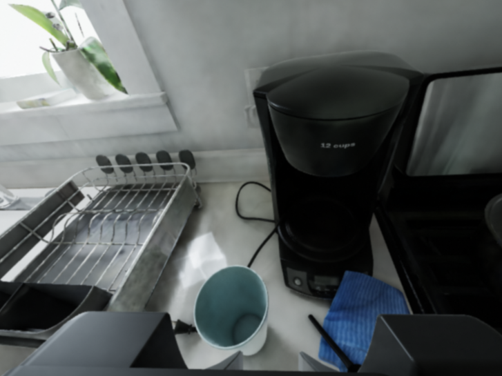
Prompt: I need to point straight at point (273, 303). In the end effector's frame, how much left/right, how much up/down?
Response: To center point (273, 303) on the tool axis, the gripper moves 0.009m right and 0.147m down.

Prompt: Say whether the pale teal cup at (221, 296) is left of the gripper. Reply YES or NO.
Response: YES

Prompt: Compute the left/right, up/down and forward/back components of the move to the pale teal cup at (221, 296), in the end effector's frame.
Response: The hand-frame displacement from the fingertips to the pale teal cup at (221, 296) is 0.067m left, 0.091m down and 0.160m forward.

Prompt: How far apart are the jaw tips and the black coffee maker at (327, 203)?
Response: The fingertips are 0.349m from the black coffee maker at (327, 203).

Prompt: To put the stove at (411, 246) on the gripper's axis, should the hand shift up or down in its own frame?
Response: To aim directly at the stove at (411, 246), the end effector must shift, in its own frame, down.

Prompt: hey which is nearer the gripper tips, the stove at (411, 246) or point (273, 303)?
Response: Point (273, 303) — that one's closer.

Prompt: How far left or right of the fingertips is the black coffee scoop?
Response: 0.092m right, roughly.

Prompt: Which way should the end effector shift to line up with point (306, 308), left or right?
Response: I'd say right.

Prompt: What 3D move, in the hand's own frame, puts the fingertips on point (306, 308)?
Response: The fingertips will meet point (306, 308) after a gripper-frame move of 0.064m right, 0.145m down and 0.204m forward.

